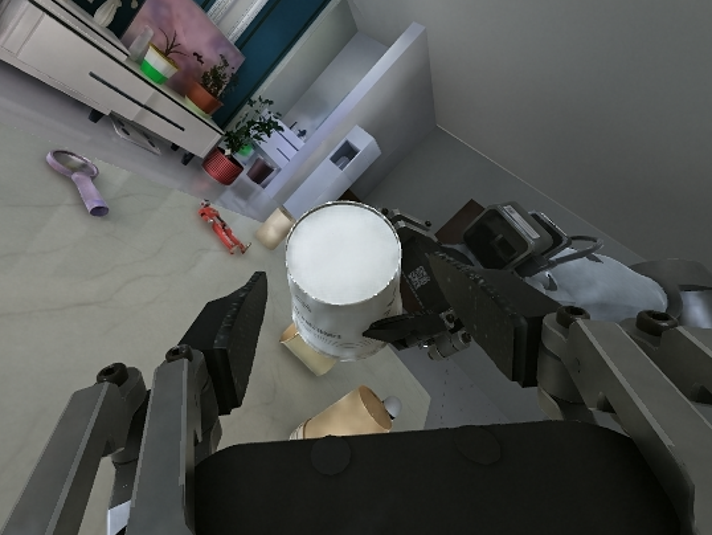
How broad is the white cup seen at [363, 274]? Reply in plain English.
Roughly 49 millimeters.
Let me check the distance from the white cup seen at [363, 274] to the beige paper roll seen at [279, 220]. Reply in plain English.
Best guess: 680 millimeters.
Which is closer to the camera if you compare the white cup seen at [363, 274] and the beige paper roll seen at [279, 220]? Reply in plain English.
The nearer one is the white cup.
